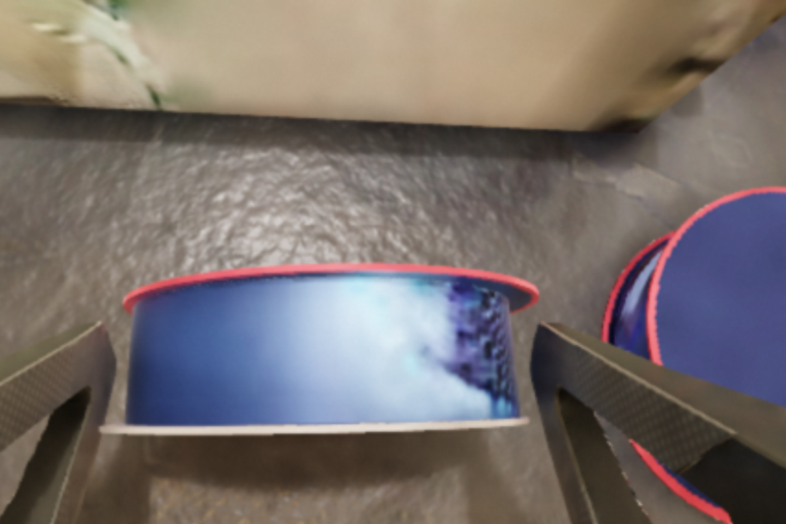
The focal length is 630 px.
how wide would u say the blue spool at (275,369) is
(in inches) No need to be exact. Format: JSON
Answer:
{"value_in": 1}
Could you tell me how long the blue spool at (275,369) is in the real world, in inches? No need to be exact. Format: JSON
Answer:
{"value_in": 3}
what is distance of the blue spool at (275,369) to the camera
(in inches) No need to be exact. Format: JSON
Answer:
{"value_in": 4}
